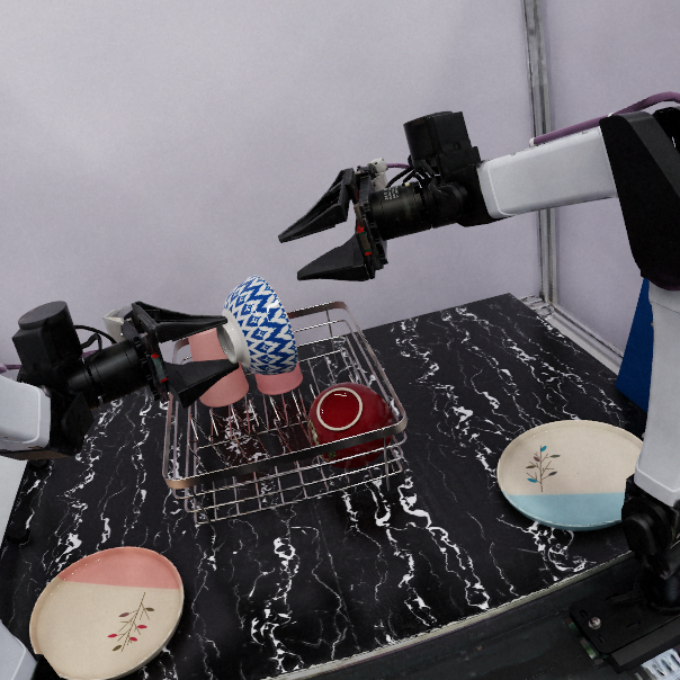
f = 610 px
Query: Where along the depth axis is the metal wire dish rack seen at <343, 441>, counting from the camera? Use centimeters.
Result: 70.5
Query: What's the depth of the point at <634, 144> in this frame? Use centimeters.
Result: 34.2
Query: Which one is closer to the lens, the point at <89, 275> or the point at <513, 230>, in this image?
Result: point at <89, 275>
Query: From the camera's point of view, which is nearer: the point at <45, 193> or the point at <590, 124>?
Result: point at <590, 124>
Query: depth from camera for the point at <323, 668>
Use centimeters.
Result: 55.9
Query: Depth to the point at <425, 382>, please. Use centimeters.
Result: 99.7
